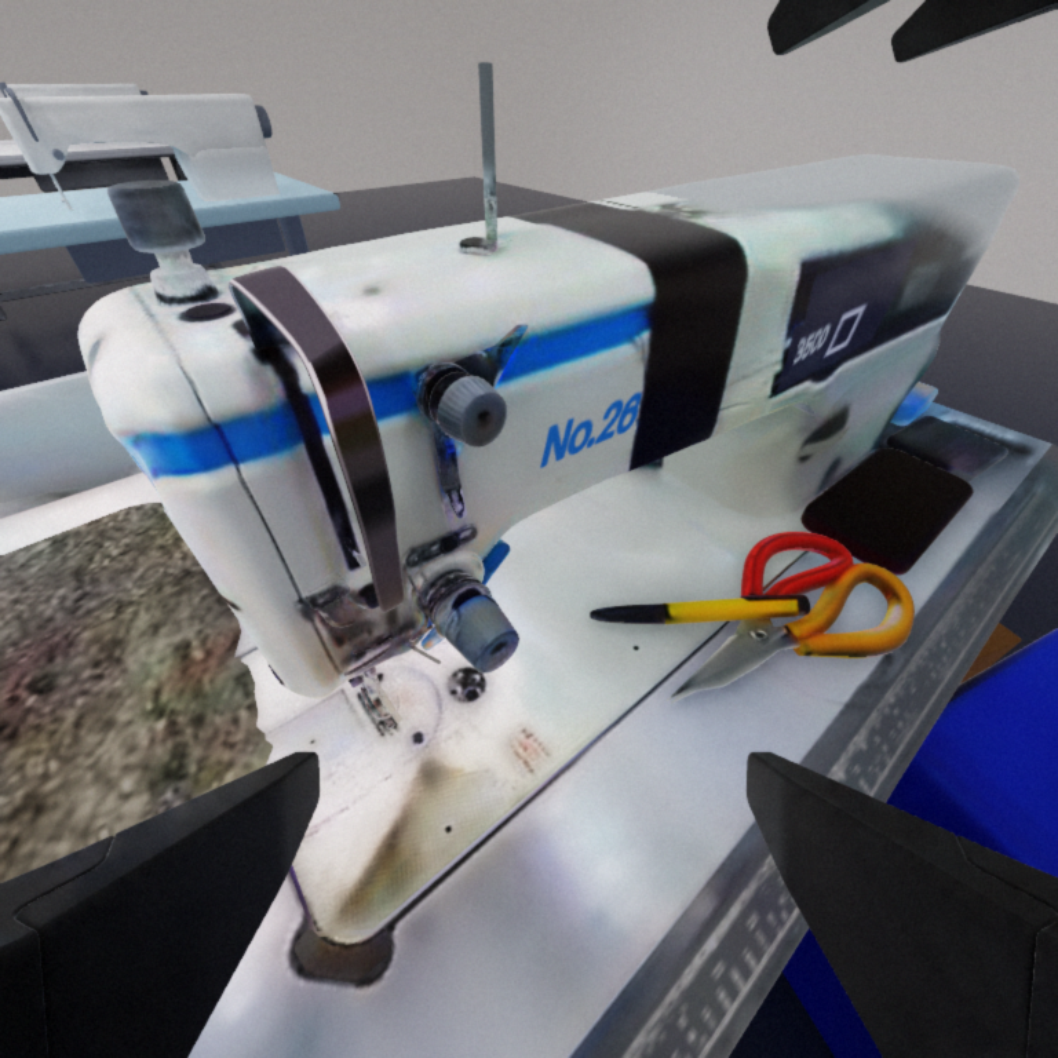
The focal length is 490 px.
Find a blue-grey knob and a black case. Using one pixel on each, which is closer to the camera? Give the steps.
Blue-grey knob: pixel (481, 641), depth ≈ 16.4 cm
Black case: pixel (912, 492), depth ≈ 41.1 cm
Comparison: 16.4 < 41.1
Closer: blue-grey knob
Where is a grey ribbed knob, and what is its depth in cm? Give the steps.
Position in the image: (486, 412)
Edges: (446, 388), (495, 437)
Size in pixels = √((495 - 446)² + (437 - 388)²) = 69 px
True size ≈ 1.8 cm
Depth = focal length · true size / size in pixels = 490 · 1.8 / 69 = 12.8 cm
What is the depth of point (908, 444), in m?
0.474
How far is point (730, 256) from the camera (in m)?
0.188
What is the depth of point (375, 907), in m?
0.217
